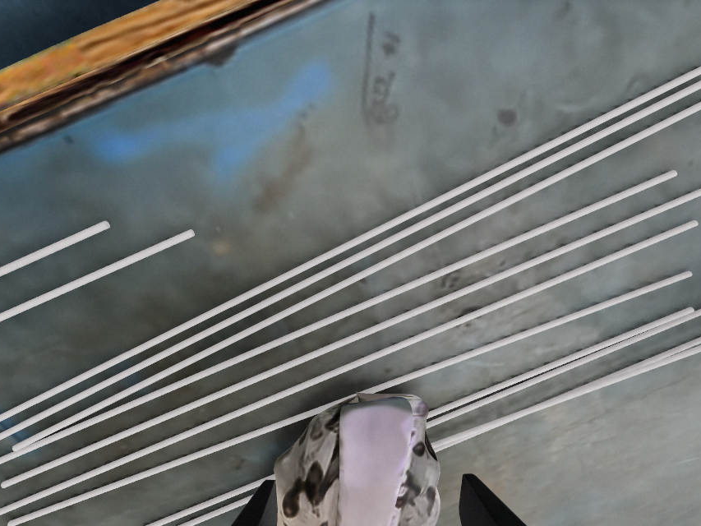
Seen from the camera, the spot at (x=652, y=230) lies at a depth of 15.7 cm.
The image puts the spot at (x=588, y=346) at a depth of 18.2 cm.
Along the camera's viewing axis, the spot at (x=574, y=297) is 16.6 cm out.
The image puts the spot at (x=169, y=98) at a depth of 10.7 cm.
